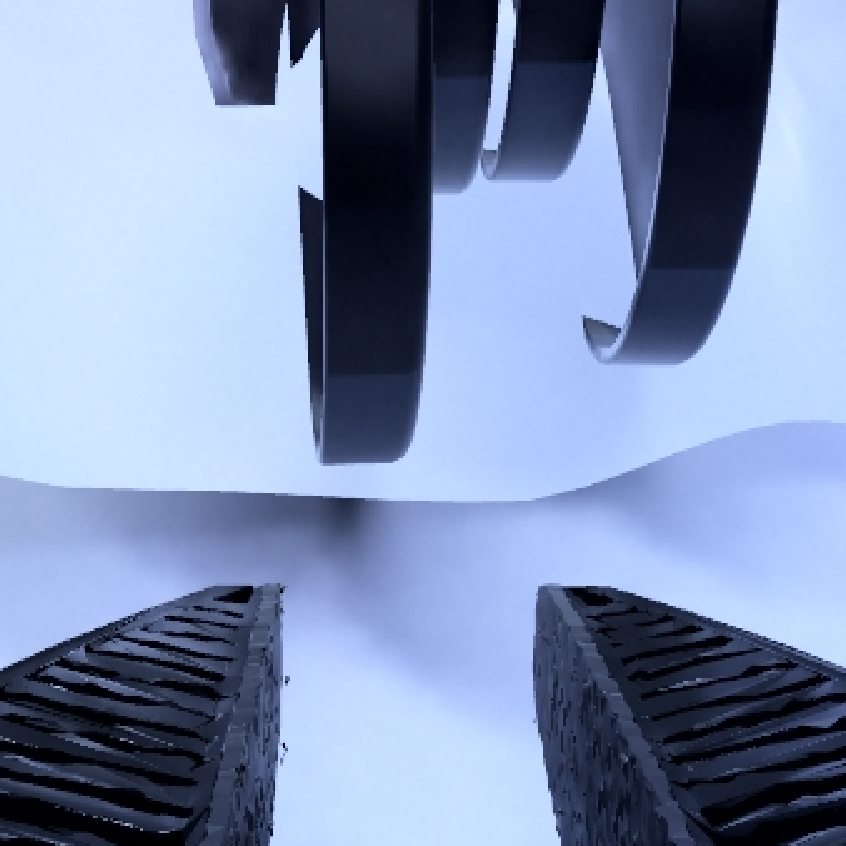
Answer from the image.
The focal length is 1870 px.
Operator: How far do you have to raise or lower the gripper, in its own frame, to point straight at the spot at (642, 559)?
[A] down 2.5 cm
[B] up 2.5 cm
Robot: [A] down 2.5 cm
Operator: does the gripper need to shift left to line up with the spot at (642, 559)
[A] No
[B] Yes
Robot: [A] No
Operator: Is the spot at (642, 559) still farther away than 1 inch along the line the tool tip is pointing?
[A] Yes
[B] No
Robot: [A] Yes
